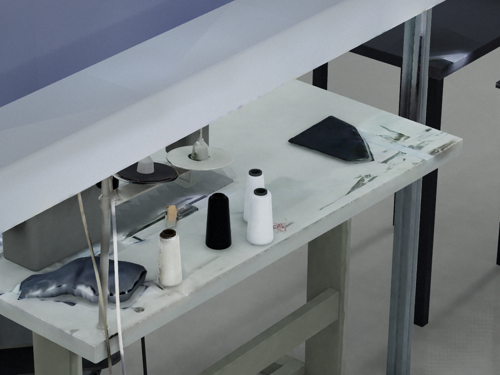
Tell me the actual length of the black thread cone at <220, 210>. In metres, please. Tell me briefly.
About 0.12 m, I think.
how wide the white thread cone at <261, 210> is (metres)? Tell me briefly.
That'd be about 0.05 m.
width check, the black thread cone at <220, 210> vs 0.1 m: is it wider
no
Let me know the length of the white thread cone at <261, 210>. In metres, please. Tell me briefly.
I'd guess 0.12 m.
